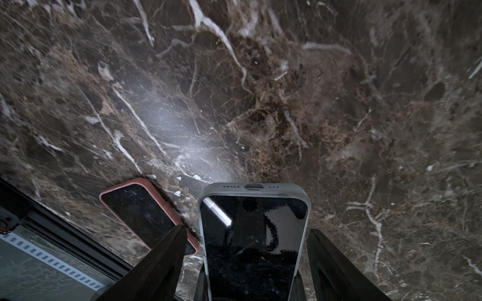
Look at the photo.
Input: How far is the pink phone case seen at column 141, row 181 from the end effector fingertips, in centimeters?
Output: approximately 15.8 cm
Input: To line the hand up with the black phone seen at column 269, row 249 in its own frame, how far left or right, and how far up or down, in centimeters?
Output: right 1.7 cm / down 2.9 cm
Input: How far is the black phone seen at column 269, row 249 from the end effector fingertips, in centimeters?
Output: approximately 3.5 cm
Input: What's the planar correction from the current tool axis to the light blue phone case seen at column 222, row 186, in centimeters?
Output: left 1.5 cm / up 2.1 cm
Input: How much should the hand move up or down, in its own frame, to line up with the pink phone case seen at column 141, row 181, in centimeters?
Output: down 3.2 cm
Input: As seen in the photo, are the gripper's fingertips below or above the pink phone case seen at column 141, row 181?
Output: below
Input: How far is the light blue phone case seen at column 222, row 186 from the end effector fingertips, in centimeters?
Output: approximately 3.2 cm
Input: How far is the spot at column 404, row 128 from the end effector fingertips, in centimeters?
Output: approximately 18.9 cm
